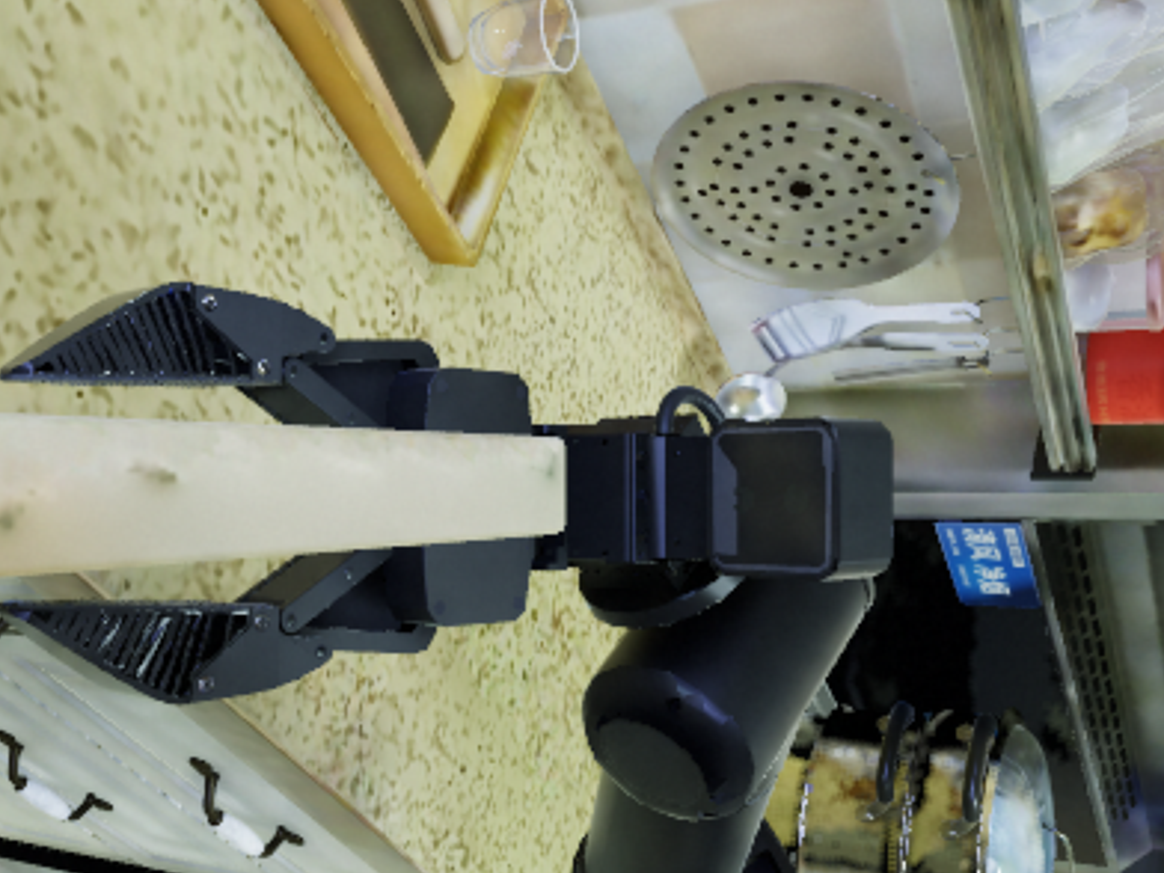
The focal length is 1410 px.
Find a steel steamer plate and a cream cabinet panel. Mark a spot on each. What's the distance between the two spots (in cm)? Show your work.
Steel steamer plate: pixel (737, 170), depth ≈ 110.5 cm
Cream cabinet panel: pixel (34, 743), depth ≈ 111.7 cm
Offset in the image plane ≈ 71.6 cm
Depth offset = 111.7 - 110.5 = 1.2 cm
Distance = √(offset in the image plane² + depth offset²) = √(71.6² + 1.2²) = 71.6 cm
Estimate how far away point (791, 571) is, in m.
0.403
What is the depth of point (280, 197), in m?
0.816
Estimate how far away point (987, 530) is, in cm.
125.0
